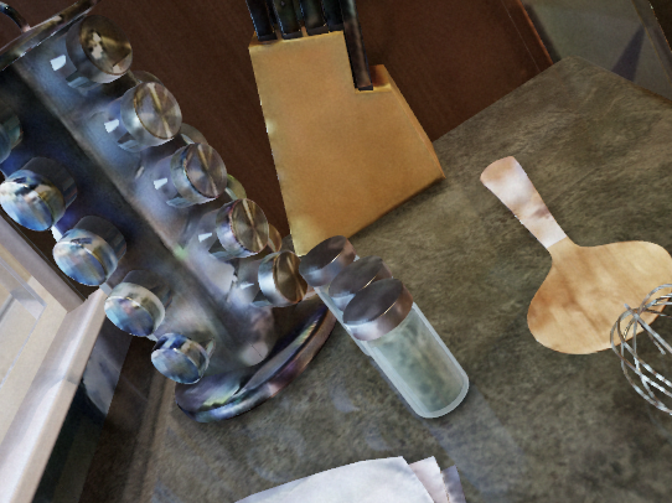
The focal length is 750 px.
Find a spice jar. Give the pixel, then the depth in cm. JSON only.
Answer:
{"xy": [434, 371], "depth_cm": 47.0}

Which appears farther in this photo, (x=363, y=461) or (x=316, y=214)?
(x=316, y=214)

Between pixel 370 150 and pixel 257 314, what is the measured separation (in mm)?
210

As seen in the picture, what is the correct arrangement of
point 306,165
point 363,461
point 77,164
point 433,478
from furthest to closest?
point 306,165
point 77,164
point 363,461
point 433,478

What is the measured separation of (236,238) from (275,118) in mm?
179

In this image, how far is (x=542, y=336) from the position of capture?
49.1cm

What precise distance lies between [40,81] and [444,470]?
0.381 meters

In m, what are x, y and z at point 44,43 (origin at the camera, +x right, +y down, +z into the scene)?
(-0.211, -0.150, 0.546)

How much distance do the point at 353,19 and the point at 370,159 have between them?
0.448 feet

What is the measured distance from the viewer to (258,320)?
0.643 m

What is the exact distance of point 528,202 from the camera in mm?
628

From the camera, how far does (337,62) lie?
70.4cm

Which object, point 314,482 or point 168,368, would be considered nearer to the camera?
point 314,482

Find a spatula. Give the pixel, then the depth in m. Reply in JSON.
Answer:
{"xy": [588, 321], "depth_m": 0.476}

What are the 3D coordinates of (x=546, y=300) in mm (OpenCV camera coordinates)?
(145, 34, 517)

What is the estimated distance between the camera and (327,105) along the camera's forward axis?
0.722 meters

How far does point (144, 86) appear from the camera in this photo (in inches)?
22.00

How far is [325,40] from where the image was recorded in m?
0.694

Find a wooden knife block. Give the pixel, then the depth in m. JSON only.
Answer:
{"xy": [332, 134], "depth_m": 0.735}

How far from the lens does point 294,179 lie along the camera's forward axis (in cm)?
75.5
